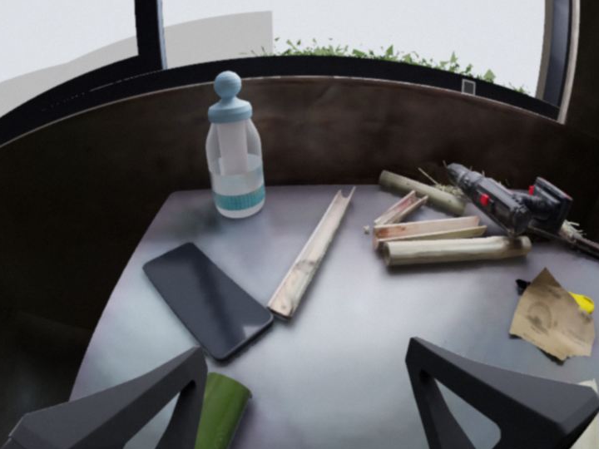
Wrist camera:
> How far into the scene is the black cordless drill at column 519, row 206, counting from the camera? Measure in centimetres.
approximately 29.1 cm
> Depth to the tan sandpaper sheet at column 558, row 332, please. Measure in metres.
approximately 0.202 m
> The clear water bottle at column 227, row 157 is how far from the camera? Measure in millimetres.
approximately 345 mm
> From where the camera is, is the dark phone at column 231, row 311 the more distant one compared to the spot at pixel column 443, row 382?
yes
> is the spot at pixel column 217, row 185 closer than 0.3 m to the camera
no
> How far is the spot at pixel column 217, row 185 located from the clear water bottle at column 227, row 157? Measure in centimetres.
approximately 5.2 cm
